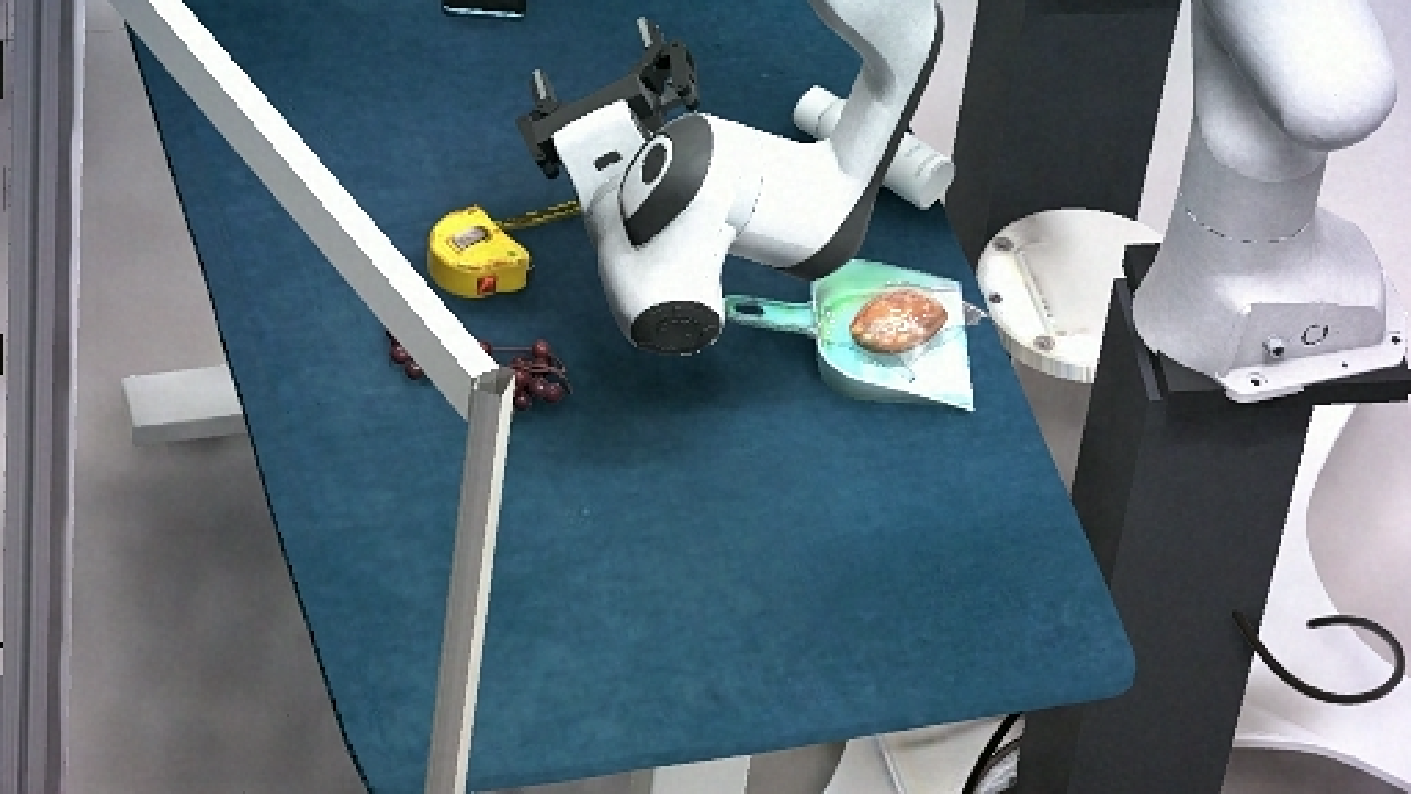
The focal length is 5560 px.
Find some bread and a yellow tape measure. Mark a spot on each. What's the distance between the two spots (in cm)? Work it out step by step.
Bread: pixel (894, 323), depth ≈ 444.9 cm
Yellow tape measure: pixel (461, 238), depth ≈ 448.0 cm
Offset in the image plane ≈ 35.4 cm
Depth offset = 448.0 − 444.9 = 3.1 cm
Total distance = √(offset in the image plane² + depth offset²) = √(35.4² + 3.1²) = 35.5 cm
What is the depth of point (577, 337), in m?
4.464
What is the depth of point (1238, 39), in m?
4.206
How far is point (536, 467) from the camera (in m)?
4.359
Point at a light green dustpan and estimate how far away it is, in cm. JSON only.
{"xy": [872, 379], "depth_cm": 445.9}
